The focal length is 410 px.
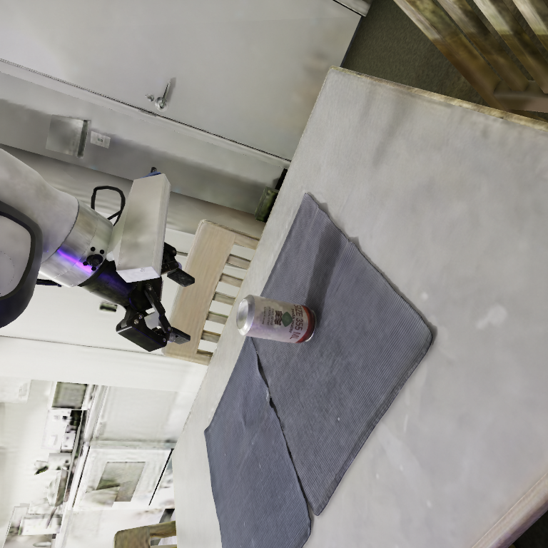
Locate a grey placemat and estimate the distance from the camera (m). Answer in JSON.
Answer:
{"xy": [353, 353], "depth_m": 0.575}

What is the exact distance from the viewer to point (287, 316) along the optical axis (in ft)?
2.141

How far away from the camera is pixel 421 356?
46.3cm

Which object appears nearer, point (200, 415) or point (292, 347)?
point (292, 347)

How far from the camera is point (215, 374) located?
1094 millimetres

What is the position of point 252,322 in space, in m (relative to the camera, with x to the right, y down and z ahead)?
(-0.032, 0.073, 0.626)

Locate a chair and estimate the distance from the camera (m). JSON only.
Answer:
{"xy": [516, 94], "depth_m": 0.671}

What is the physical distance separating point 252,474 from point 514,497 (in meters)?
0.531

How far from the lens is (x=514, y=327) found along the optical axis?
0.374 m

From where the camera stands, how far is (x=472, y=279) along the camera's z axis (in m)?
0.426

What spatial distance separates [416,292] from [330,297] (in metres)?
0.182

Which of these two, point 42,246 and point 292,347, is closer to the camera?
point 42,246

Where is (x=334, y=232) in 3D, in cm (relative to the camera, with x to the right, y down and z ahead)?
(10.0, -6.8, 68.7)

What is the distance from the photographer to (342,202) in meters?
0.687

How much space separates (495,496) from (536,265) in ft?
0.674

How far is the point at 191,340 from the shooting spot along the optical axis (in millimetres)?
1185

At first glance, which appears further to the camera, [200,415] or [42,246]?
[200,415]

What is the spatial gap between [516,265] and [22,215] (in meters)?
0.449

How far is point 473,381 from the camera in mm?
401
